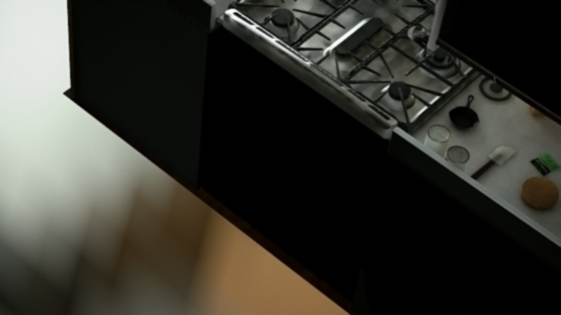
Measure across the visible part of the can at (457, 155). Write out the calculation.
Real size ≈ 7.3 cm
Edges: (448, 149), (467, 162)
Apparent size = √((467 - 448)² + (162 - 149)²) = 23 px
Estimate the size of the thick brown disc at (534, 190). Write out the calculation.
Real size ≈ 11.5 cm
Edges: (522, 185), (556, 201)
Apparent size = √((556 - 522)² + (201 - 185)²) = 38 px
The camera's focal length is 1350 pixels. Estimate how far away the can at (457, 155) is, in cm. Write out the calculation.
Distance = focal length · real size / apparent size = 1350 · 7.3 / 23 = 428.5 cm
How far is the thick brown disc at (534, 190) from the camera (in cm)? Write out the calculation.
Distance = focal length · real size / apparent size = 1350 · 11.5 / 38 = 408.6 cm
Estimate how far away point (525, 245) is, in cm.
402.1
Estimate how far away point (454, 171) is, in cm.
406.4
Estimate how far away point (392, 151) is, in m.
4.206
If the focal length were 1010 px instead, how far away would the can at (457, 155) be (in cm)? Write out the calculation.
Distance = focal length · real size / apparent size = 1010 · 7.3 / 23 = 320.6 cm
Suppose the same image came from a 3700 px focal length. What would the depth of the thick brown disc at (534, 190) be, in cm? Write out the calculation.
Distance = focal length · real size / apparent size = 3700 · 11.5 / 38 = 1119.7 cm
